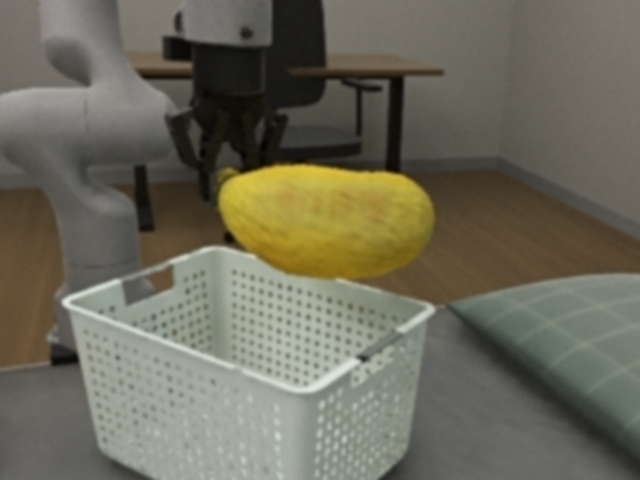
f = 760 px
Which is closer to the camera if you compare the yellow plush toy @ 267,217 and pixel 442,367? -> The yellow plush toy @ 267,217.
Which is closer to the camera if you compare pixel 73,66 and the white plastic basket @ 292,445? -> The white plastic basket @ 292,445.
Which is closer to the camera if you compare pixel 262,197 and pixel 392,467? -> Pixel 262,197.
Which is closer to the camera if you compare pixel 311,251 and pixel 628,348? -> Pixel 311,251.
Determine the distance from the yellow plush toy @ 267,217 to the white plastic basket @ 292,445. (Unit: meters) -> 0.220 m.
